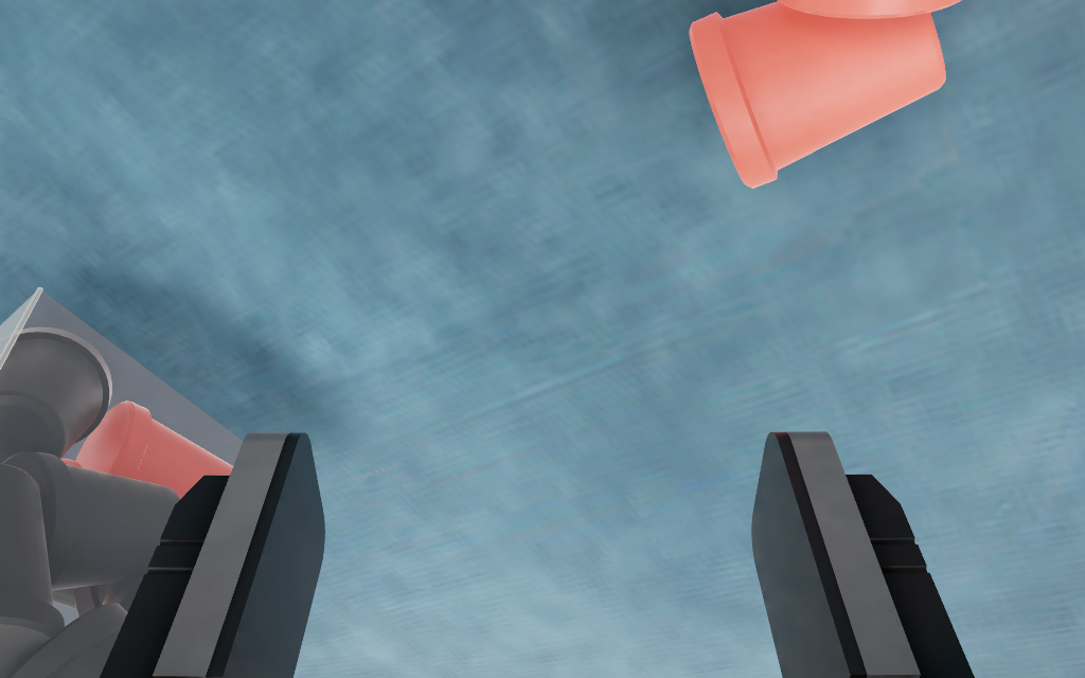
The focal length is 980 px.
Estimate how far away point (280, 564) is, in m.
0.111
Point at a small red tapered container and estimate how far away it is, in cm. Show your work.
Position in the image: (826, 95)
Edge pixels: (712, 108), (934, 25)
Size in the image = √((934 - 712)² + (108 - 25)²) = 237 px
Real size ≈ 3.4 cm
Distance from the camera = focal length · real size / size in the image = 980 · 3.4 / 237 = 14.1 cm
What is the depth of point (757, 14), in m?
0.154
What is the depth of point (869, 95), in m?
0.150
